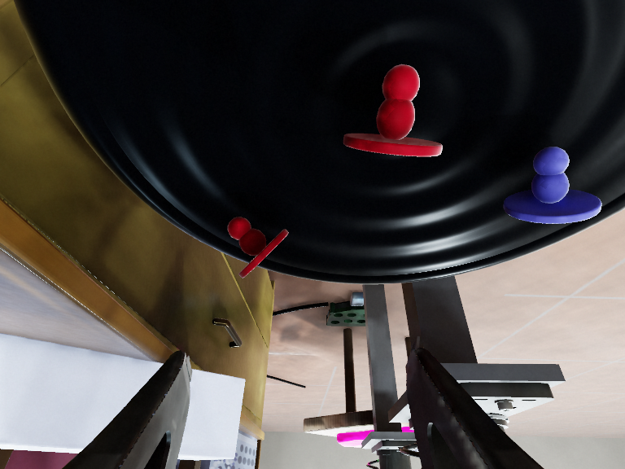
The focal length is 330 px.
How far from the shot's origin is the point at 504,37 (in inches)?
5.34

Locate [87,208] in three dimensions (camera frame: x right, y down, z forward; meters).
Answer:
(-0.138, -0.016, 0.204)

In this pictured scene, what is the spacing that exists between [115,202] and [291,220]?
124mm

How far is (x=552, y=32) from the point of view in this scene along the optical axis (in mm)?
132

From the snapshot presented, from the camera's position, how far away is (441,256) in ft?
0.825

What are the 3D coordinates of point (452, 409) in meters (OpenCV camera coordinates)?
(0.032, 0.040, 0.076)

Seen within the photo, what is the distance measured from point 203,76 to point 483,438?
0.160 meters

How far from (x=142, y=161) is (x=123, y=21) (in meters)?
0.070

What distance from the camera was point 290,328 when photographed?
123.3cm

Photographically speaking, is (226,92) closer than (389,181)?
Yes

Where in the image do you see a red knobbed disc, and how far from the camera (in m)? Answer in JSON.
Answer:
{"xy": [398, 120], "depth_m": 0.128}

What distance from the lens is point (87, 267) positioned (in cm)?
20.3

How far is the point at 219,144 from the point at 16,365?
0.622ft

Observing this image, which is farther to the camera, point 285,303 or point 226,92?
point 285,303

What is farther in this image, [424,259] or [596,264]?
[596,264]

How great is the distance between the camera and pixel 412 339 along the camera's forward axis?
0.388 meters

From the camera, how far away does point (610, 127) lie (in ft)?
0.528

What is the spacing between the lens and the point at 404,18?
0.131 metres
